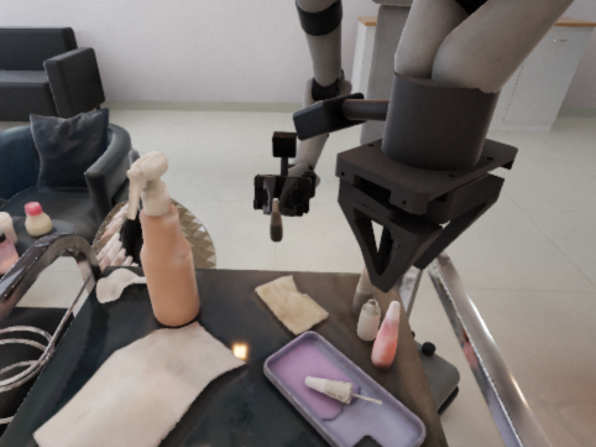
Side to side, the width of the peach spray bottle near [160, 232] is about fifty-three millimetres.
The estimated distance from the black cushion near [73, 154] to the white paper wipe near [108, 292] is one thousand two hundred seventy-two millimetres.
